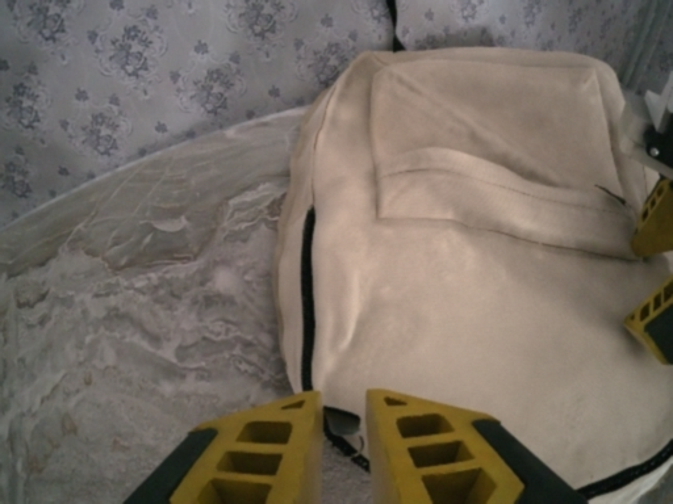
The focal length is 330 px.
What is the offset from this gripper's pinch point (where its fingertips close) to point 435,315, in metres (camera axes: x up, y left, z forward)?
(0.016, -0.042, 0.051)

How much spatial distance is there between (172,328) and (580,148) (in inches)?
13.15

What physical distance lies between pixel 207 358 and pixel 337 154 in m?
0.142

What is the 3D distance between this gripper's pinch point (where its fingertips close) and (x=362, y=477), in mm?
71

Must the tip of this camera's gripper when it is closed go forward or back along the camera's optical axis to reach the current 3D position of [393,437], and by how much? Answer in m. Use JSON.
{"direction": "back", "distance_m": 0.034}

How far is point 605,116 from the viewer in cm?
21.8

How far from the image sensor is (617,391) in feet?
0.391

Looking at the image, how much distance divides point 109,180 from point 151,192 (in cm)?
6.3

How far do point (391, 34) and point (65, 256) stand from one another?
1.193 feet

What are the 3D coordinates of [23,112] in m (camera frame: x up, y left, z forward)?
(0.125, 0.279, 0.181)

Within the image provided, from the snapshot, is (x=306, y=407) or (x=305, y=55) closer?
(x=306, y=407)

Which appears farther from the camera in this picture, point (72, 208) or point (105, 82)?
point (72, 208)

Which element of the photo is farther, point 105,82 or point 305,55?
point 305,55

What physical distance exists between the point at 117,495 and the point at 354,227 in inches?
7.61

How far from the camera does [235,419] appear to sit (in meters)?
0.066

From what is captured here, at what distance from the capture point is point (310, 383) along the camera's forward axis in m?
0.120

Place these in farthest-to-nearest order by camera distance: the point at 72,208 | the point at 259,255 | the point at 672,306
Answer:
1. the point at 72,208
2. the point at 259,255
3. the point at 672,306

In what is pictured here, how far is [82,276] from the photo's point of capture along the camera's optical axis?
193mm

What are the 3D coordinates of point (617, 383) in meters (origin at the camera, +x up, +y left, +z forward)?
(-0.070, -0.150, 0.122)

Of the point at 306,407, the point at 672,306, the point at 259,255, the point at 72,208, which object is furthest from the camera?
the point at 72,208

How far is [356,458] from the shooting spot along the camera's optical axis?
0.344 ft

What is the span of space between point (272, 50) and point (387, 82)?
10.9 centimetres

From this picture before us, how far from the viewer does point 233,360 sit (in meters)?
0.163

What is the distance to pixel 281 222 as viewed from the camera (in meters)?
0.212

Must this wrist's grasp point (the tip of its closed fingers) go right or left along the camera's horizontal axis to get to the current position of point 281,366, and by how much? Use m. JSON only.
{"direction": "left", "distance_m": 0.030}

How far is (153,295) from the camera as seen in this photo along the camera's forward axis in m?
0.184

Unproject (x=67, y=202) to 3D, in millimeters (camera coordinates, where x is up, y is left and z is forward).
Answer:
(47, 254, 239)
